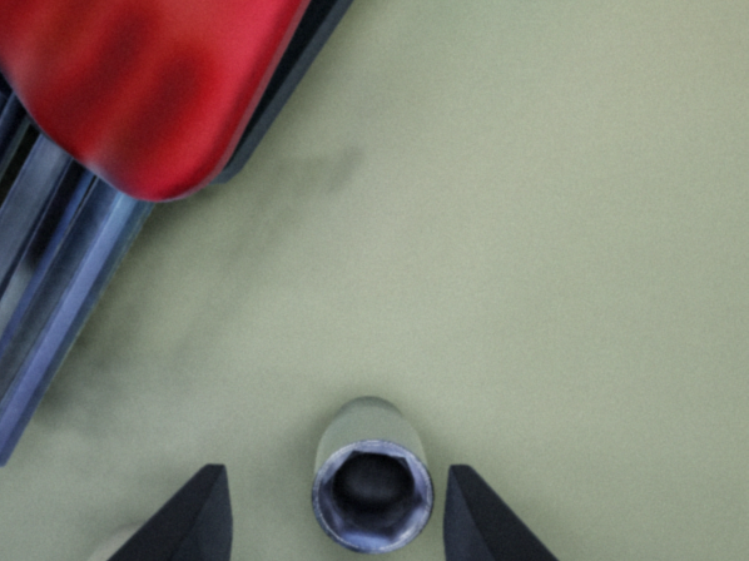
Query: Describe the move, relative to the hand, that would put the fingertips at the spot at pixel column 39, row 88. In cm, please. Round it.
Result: left: 4, then up: 6, then forward: 2
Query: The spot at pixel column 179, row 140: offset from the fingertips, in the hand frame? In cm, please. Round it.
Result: left: 2, then up: 5, then forward: 1
